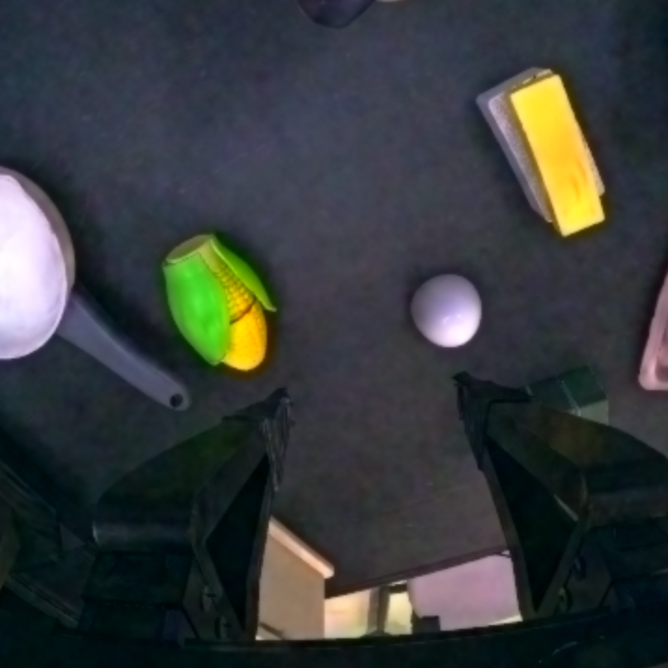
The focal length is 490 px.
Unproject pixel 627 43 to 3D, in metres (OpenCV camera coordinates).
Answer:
(0.145, -0.158, 0.192)

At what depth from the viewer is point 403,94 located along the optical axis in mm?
216

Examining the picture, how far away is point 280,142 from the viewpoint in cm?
22.9

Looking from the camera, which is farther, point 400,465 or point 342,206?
point 400,465

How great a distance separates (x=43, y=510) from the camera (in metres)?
0.31

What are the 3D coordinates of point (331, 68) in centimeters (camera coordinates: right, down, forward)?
(-0.3, -12.7, 21.0)

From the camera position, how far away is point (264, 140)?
229 mm

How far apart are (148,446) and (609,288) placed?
13.08 inches

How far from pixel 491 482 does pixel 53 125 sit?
0.26 metres

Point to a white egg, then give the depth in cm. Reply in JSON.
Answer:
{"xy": [435, 305], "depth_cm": 25.4}

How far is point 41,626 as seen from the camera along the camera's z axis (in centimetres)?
6.3

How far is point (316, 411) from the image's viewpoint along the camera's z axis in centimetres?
31.9

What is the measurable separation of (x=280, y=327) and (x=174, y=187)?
101 millimetres

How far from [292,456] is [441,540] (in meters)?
0.17

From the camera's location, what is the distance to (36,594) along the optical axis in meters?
0.46

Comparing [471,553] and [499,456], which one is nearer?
[499,456]

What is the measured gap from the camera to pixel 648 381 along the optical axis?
11.46 inches

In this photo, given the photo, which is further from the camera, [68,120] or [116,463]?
[116,463]
